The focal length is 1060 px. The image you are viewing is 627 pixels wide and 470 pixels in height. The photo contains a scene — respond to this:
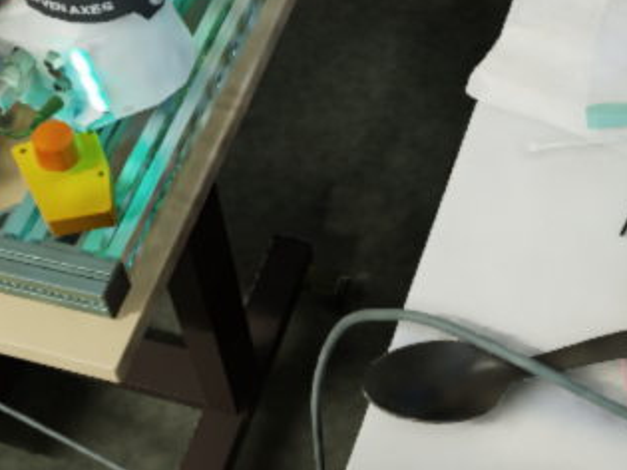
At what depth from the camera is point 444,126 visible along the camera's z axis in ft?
6.69

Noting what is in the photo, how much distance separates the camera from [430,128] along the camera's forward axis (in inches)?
80.26

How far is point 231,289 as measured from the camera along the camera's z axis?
1412 millimetres

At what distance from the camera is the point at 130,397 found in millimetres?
1752

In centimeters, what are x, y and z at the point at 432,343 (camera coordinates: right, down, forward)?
(8.4, 7.6, 74.3)

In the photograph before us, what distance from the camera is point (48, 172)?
0.96m

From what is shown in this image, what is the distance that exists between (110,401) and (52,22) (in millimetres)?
926

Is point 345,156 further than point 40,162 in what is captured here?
Yes

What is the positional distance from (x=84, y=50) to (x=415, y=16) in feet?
4.48

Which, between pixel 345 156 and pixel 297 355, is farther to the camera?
pixel 345 156

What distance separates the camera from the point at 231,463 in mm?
1569

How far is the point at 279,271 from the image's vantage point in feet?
5.65

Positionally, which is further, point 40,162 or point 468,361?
point 40,162

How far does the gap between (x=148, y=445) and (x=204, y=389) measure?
0.739 feet

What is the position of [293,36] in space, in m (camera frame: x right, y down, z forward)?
(-0.040, -0.407, 2.214)

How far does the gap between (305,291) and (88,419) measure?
0.42 meters

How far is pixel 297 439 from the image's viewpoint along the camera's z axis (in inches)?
66.22
